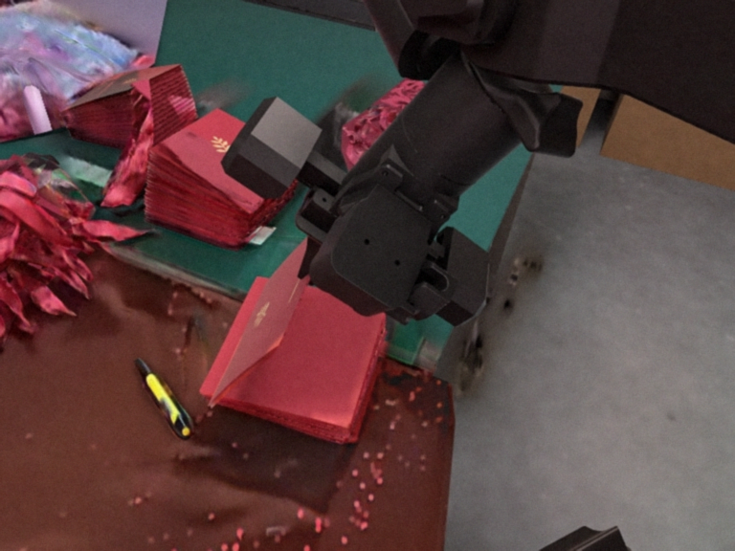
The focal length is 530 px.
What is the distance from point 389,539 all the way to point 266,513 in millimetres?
104

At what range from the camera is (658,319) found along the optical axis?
4.569 feet

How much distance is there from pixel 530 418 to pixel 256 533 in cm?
84.4

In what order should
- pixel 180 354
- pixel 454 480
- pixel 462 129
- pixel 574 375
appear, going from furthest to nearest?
pixel 574 375 → pixel 454 480 → pixel 180 354 → pixel 462 129

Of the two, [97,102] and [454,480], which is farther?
[454,480]

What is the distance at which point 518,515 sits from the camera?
0.986m

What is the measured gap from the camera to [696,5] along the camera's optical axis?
0.146 meters

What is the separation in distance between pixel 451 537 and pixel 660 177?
1588mm

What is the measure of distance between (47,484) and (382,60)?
100.3 cm

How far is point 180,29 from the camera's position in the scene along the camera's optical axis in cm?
120.7

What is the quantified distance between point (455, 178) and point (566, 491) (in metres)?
0.949

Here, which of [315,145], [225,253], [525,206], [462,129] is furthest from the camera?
[525,206]

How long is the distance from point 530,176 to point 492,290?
0.642 metres

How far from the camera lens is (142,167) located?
684 millimetres

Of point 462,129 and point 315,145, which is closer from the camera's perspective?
point 462,129

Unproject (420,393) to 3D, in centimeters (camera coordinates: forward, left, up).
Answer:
(53.8, -5.4, -12.0)

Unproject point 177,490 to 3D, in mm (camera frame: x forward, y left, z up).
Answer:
(450, 162, -183)

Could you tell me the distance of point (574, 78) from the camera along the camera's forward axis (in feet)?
0.607

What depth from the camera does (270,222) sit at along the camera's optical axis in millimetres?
708

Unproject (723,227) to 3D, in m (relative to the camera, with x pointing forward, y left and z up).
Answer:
(1.731, -1.166, 0.158)

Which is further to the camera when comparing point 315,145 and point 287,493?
point 315,145

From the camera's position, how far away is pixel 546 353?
1.280m

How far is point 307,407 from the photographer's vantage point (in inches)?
18.18
